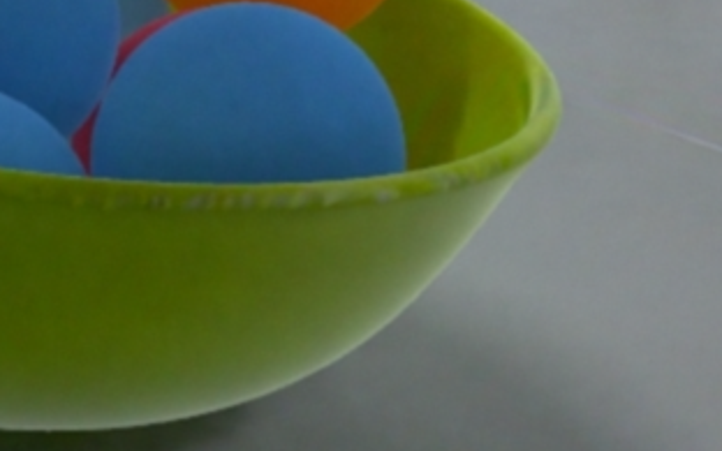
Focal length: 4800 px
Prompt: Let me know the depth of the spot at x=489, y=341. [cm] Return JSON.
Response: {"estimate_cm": 68.0}

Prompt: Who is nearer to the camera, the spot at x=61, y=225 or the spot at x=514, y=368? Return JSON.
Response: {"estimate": "spot at x=61, y=225"}

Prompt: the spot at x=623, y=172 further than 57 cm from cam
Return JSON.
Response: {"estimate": true}

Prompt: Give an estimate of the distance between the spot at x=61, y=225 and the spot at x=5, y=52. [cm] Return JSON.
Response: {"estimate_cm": 5.5}

